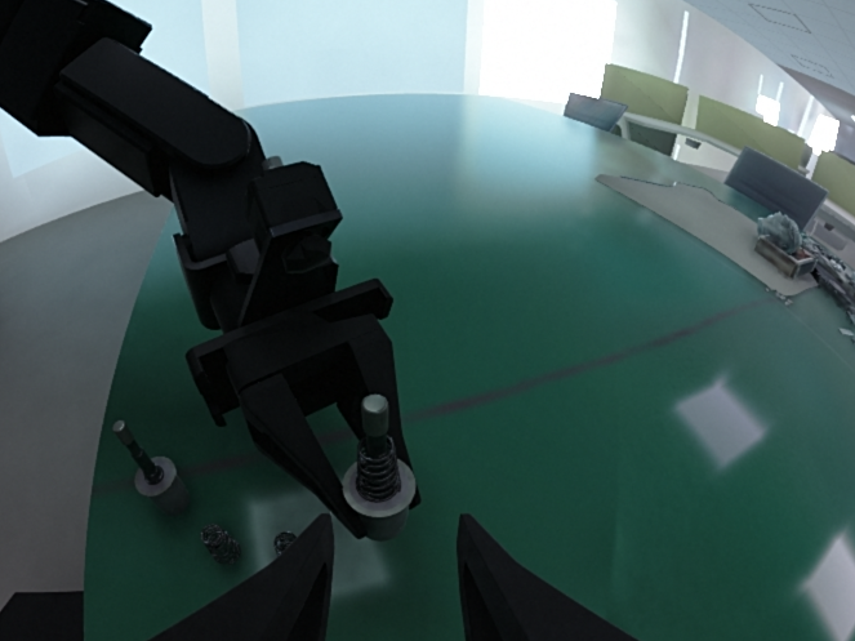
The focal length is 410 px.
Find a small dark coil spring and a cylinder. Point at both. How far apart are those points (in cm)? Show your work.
Small dark coil spring: at (392, 452), depth ≈ 14.5 cm
Cylinder: at (377, 515), depth ≈ 15.5 cm
Offset across the image ≈ 2.9 cm
Depth offset = 15.5 − 14.5 = 1.0 cm
Total distance = √(offset across the image² + depth offset²) = √(2.9² + 1.0²) = 3.1 cm
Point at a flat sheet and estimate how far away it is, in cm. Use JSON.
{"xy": [724, 234], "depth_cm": 65.2}
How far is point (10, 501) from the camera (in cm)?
91.9
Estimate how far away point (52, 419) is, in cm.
119.5
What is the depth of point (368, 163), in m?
0.815
